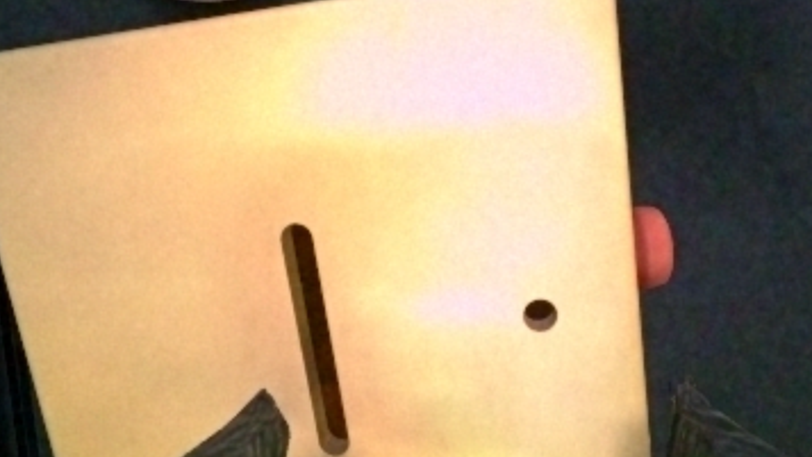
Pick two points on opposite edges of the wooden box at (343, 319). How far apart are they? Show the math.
Physical span: about 17.1 cm
Endpoints: (30, 370), (672, 267)
Apparent span = sqrt((672 - 30)^2 + (370 - 267)^2) = 650 px
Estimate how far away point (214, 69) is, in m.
0.146
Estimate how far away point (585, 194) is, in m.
0.145
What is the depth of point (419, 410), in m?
0.160
